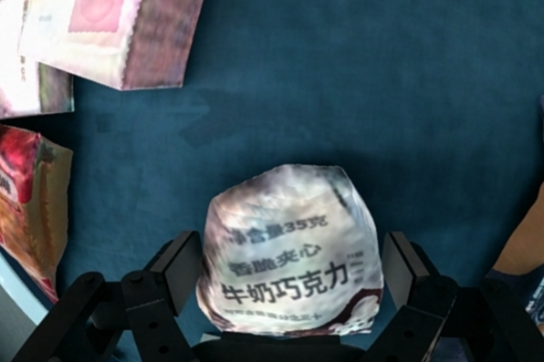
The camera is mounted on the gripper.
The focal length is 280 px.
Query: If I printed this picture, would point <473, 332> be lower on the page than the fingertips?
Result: Yes.
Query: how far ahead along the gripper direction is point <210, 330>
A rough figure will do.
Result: 2 cm.
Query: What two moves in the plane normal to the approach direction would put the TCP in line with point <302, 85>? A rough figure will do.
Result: Right 1 cm, then up 7 cm.
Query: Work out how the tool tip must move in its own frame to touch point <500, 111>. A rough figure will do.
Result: Right 12 cm, then up 7 cm, then forward 2 cm.
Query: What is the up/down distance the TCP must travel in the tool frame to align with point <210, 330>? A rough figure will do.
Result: Down 9 cm.
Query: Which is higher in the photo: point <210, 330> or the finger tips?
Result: The finger tips.
